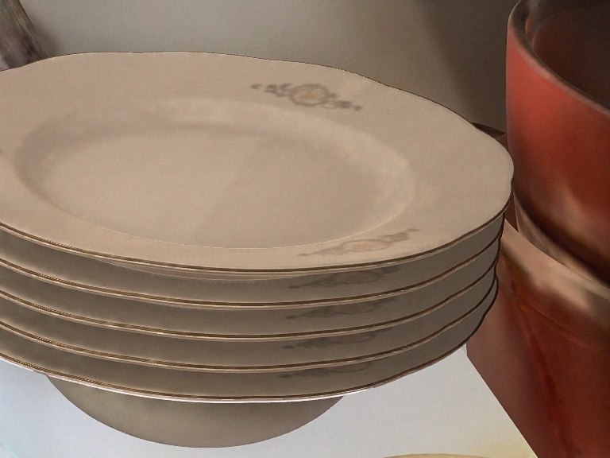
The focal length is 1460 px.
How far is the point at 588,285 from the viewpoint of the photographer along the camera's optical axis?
427mm

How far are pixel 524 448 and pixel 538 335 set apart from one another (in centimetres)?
3.5

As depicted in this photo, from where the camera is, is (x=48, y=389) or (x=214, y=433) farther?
(x=48, y=389)

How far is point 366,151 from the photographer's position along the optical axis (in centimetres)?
47.8

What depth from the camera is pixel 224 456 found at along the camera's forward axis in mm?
442

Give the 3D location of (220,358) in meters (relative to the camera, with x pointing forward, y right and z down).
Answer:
(0.380, -0.022, 0.034)

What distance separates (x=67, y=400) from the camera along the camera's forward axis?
464 millimetres

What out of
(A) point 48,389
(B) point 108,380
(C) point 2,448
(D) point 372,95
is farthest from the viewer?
(D) point 372,95

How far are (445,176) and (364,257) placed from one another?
80 mm

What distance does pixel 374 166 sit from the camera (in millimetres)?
470

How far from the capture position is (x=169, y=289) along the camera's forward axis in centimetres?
37.6

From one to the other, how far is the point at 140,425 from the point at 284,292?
73 millimetres

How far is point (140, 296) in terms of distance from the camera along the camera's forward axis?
0.364m

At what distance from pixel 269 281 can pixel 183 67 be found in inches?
5.70

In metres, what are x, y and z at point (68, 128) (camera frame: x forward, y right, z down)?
(0.472, -0.076, -0.032)

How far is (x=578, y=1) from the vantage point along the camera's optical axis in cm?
54.4

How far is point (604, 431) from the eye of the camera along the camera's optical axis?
432mm

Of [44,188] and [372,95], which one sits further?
[372,95]

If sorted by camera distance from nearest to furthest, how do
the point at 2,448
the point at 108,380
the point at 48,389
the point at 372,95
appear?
the point at 108,380
the point at 2,448
the point at 48,389
the point at 372,95

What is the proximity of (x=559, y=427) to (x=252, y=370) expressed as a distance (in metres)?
0.121

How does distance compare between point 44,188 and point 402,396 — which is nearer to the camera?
point 44,188

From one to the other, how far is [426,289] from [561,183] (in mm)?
62

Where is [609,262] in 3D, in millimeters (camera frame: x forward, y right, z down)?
(431, 90, 10)
